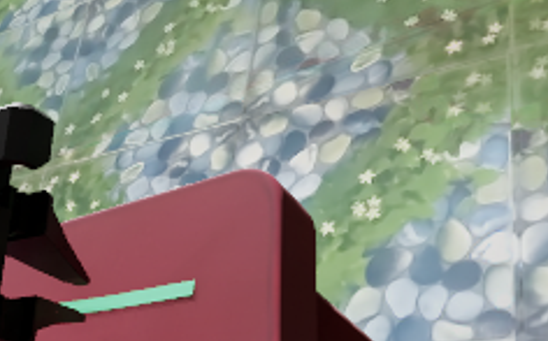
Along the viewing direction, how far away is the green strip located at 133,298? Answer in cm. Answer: 56.1 cm
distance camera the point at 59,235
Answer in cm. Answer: 51.2 cm
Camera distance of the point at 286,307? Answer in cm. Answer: 51.3 cm
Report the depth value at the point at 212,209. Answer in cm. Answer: 57.1 cm
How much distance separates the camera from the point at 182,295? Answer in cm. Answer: 54.2 cm
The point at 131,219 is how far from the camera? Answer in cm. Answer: 60.4 cm
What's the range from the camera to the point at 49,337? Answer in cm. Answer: 58.0 cm
